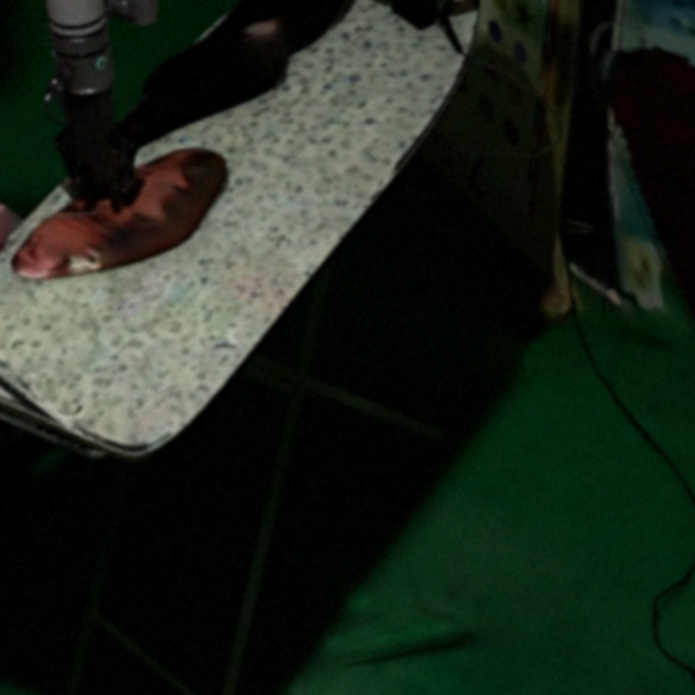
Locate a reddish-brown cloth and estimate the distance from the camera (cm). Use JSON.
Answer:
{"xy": [105, 244], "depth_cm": 281.6}

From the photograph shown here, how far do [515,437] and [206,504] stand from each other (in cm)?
43.3

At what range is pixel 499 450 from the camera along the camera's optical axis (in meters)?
3.599

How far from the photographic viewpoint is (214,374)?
2.709 meters

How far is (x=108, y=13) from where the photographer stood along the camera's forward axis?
2727mm

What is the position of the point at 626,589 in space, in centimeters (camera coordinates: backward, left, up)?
(-343.0, -35.9, -31.2)

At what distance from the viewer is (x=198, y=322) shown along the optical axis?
276.3 cm

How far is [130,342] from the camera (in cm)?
274.1

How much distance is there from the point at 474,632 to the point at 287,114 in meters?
0.756

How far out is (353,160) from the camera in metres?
2.945

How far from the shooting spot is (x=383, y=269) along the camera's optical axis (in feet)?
12.616

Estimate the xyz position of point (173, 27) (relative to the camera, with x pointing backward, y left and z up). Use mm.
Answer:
(-4224, 271, 499)

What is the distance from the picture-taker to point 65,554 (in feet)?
11.292
